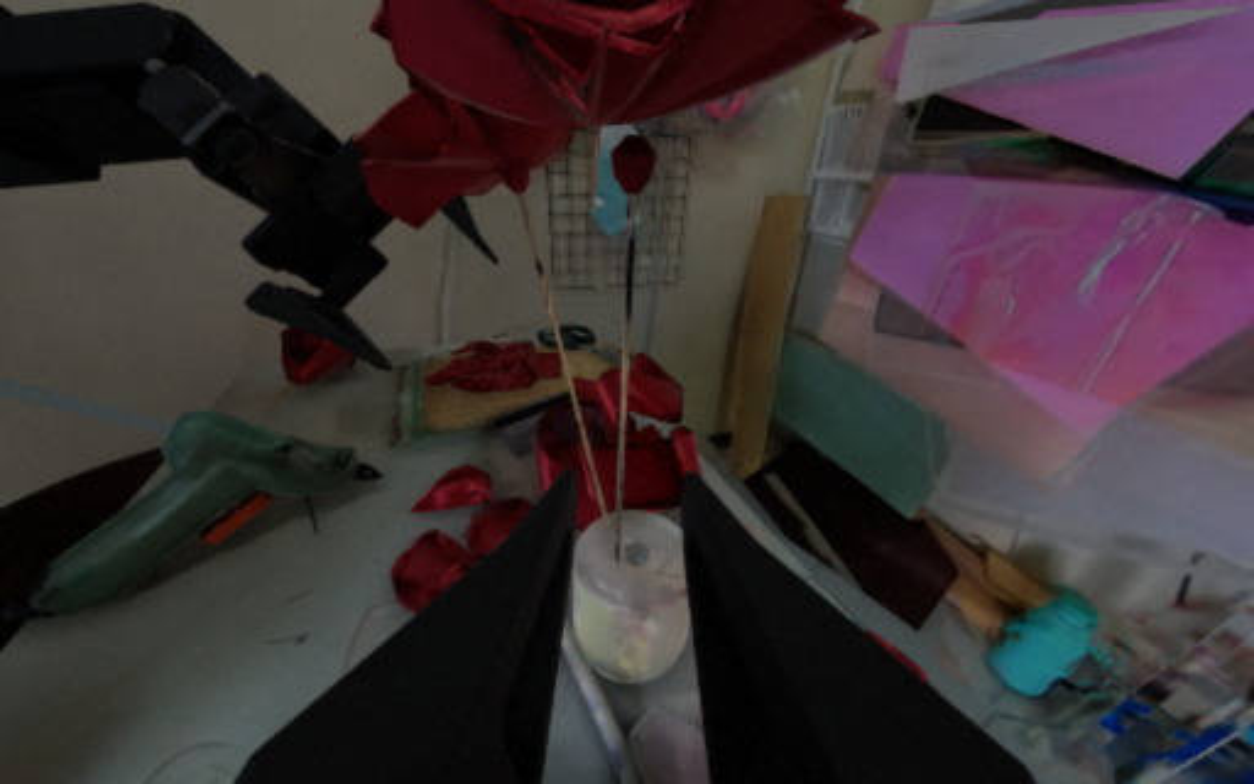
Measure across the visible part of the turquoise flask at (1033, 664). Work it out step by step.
Physical size ≈ 19.5 cm
Endpoints: (1001, 681), (1089, 637)
Size in the image = √((1089 - 1001)² + (681 - 637)²) = 98 px
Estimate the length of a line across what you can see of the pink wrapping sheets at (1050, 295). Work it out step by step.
Physical size ≈ 34.5 cm
Endpoints: (1042, 404), (1060, 184)
Size in the image = √((1060 - 1042)² + (404 - 184)²) = 221 px
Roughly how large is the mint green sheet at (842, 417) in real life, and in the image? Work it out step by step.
Physical size ≈ 47.4 cm
Endpoints: (781, 378), (931, 475)
Size in the image = √((931 - 781)² + (475 - 378)²) = 179 px
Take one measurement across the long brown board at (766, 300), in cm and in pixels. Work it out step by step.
Physical size ≈ 86.4 cm
Endpoints: (739, 475), (783, 196)
Size in the image = √((783 - 739)² + (475 - 196)²) = 282 px
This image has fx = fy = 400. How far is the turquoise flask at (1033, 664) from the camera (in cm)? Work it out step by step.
Depth = focal length × physical size / size in the image = 400 × 19.5 / 98 = 79.6 cm
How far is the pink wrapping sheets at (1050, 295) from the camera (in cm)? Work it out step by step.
Depth = focal length × physical size / size in the image = 400 × 34.5 / 221 = 62.4 cm
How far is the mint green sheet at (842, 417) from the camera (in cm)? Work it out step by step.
Depth = focal length × physical size / size in the image = 400 × 47.4 / 179 = 105.9 cm
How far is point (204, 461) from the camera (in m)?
0.21
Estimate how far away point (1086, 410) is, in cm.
61.5
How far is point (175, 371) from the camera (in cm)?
85.5
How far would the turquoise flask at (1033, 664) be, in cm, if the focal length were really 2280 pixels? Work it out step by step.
Depth = focal length × physical size / size in the image = 2280 × 19.5 / 98 = 453.7 cm
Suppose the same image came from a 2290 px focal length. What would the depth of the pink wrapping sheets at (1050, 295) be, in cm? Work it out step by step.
Depth = focal length × physical size / size in the image = 2290 × 34.5 / 221 = 357.5 cm
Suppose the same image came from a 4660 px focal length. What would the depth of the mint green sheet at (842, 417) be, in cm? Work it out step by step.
Depth = focal length × physical size / size in the image = 4660 × 47.4 / 179 = 1234.0 cm
